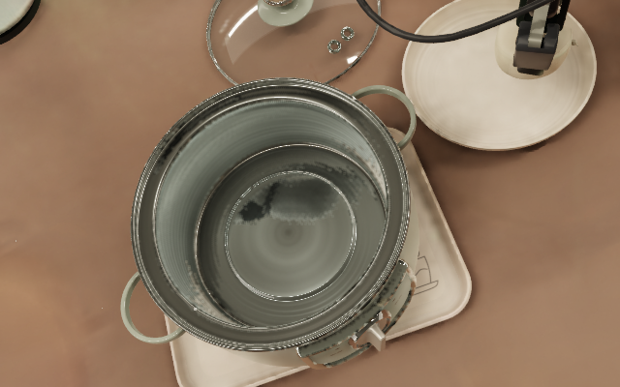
lens-to-point (x=95, y=358) distance: 64.2 cm.
depth to point (x=135, y=235): 51.9 cm.
viewer distance to the light green pot located at (x=319, y=261): 56.7 cm.
dist the light green pot located at (x=319, y=261) to point (x=95, y=358): 27.4 cm.
point (x=480, y=289) distance to camera: 58.3 cm.
front-most of point (x=461, y=337), point (x=60, y=96): Point (x=461, y=337).
spatial distance point (x=393, y=22) to point (x=480, y=289): 33.8 cm.
